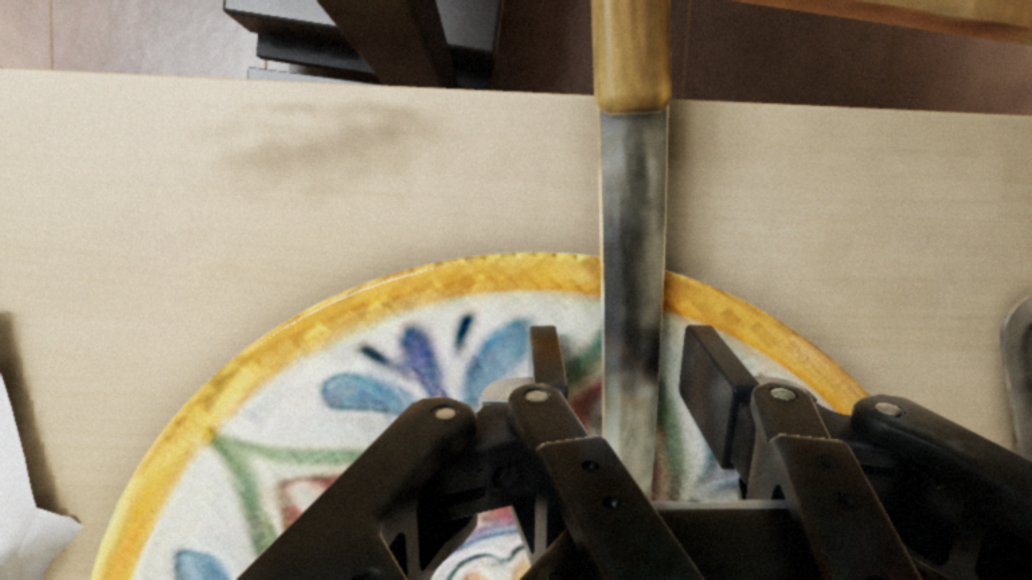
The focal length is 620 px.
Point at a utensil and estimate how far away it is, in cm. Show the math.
Location: (640, 207)
Endpoints: (600, 250), (665, 249)
Apparent size = √((665 - 600)² + (250 - 249)²) = 65 px
True size ≈ 1.7 cm
Distance = focal length · true size / apparent size = 620 · 1.7 / 65 = 16.2 cm
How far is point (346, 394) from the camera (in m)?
0.176
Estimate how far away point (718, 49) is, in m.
1.080
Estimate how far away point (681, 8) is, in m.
1.072
